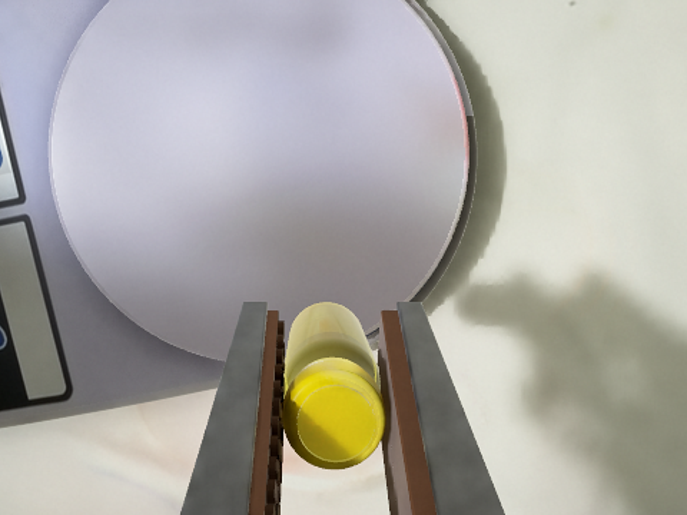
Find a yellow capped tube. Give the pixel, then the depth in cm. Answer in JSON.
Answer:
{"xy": [347, 421], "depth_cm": 10.4}

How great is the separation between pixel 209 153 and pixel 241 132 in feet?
0.04

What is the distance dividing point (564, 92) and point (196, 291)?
0.16 metres

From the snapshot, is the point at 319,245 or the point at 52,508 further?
the point at 52,508

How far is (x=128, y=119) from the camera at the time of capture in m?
0.22

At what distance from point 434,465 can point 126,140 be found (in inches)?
6.76

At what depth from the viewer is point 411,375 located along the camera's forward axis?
0.345 ft

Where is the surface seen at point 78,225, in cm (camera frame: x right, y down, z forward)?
(-9.0, -1.1, 22.5)

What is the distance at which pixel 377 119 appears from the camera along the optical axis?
227mm

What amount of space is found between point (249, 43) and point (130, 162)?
0.06m

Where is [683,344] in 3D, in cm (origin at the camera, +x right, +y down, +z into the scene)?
(13.9, 3.6, 28.3)

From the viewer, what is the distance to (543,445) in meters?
0.28

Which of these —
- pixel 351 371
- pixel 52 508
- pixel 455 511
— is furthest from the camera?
pixel 52 508

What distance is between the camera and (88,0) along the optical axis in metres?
0.23

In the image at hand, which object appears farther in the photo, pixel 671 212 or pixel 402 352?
pixel 671 212

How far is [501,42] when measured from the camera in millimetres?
266

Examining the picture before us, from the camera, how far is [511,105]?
0.27 meters

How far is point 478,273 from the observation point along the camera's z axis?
0.28 meters
